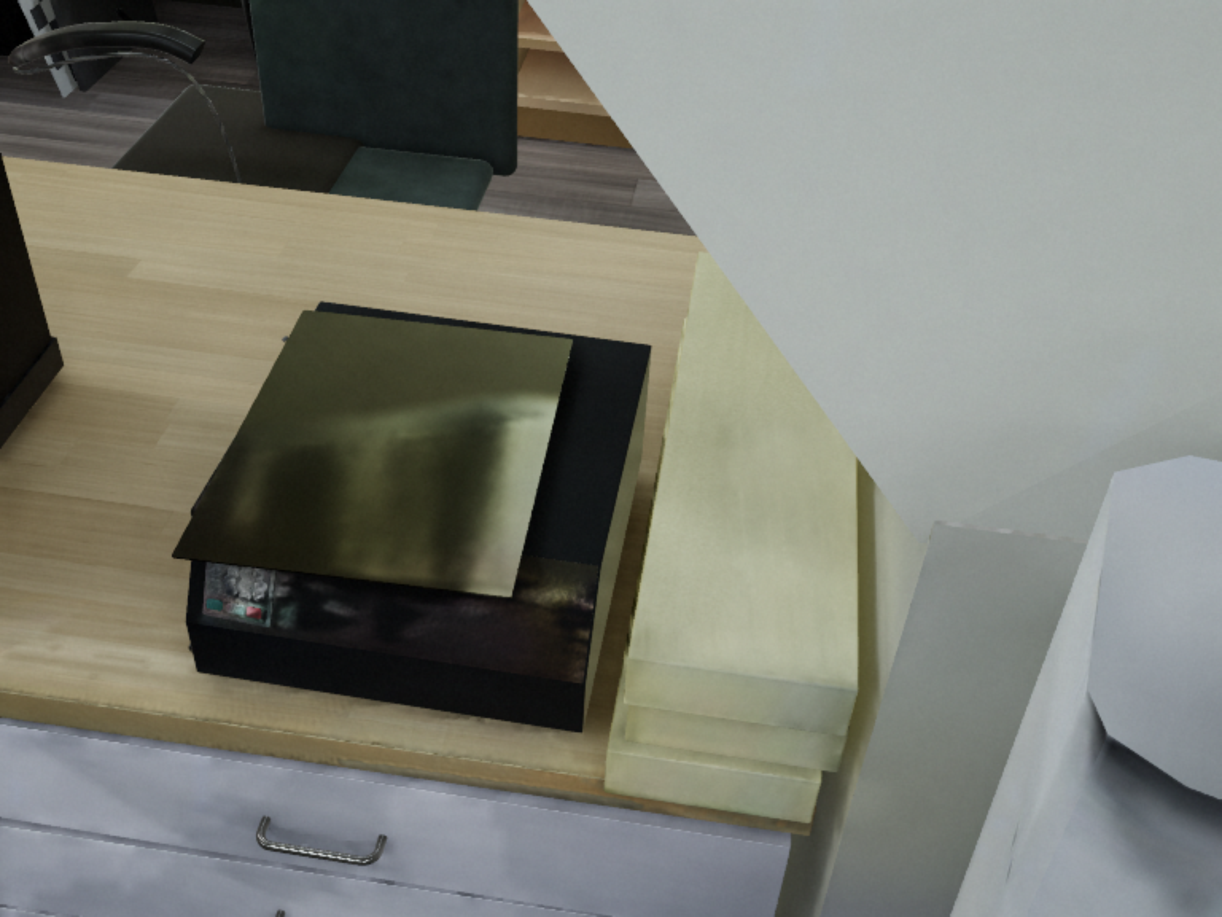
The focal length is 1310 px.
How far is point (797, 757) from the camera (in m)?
0.964
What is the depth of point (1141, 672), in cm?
50.3
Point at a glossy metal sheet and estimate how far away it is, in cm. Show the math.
Location: (463, 452)
Endpoints: (237, 432), (542, 469)
Span in pixels = sqrt((542 - 237)**2 + (469 - 432)**2) = 307 px
True span ~ 24.7 cm
Depth = focal length * true span / span in pixels = 1310 * 24.7 / 307 = 105.4 cm
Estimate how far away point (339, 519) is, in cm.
97.6
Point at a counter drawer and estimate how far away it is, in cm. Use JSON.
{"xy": [452, 817], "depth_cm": 106.6}
